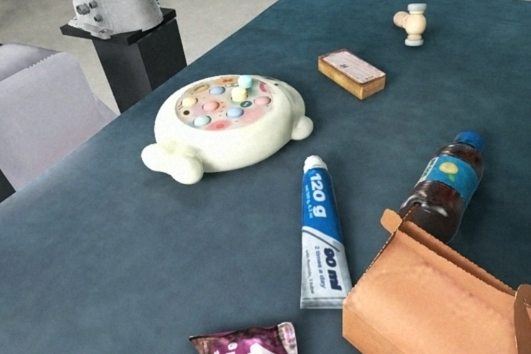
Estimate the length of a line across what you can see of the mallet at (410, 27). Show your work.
True size ≈ 7.3 cm
Edge pixels: (410, 4), (410, 45)
Size in the image = 45 − 4 = 41 px
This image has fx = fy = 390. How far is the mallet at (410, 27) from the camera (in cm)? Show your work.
Distance from the camera = focal length × true size ÷ size in the image = 390 × 7.3 ÷ 41 = 69.4 cm
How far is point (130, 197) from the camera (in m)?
0.491
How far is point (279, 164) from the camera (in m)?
0.518
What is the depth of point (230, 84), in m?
0.587
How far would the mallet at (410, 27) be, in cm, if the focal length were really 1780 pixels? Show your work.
Distance from the camera = focal length × true size ÷ size in the image = 1780 × 7.3 ÷ 41 = 316.9 cm
